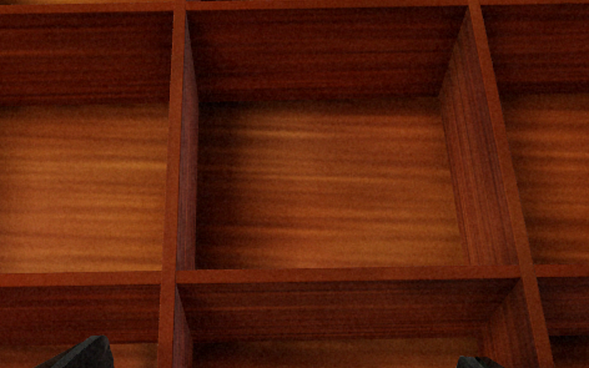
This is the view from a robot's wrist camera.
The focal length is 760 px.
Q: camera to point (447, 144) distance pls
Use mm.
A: 248 millimeters
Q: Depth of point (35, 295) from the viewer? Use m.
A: 0.180 meters
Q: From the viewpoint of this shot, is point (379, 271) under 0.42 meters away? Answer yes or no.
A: Yes
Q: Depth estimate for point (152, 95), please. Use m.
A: 0.251 meters
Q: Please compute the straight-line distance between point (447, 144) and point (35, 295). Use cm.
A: 13.7 centimeters
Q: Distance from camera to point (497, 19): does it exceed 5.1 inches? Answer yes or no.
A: Yes
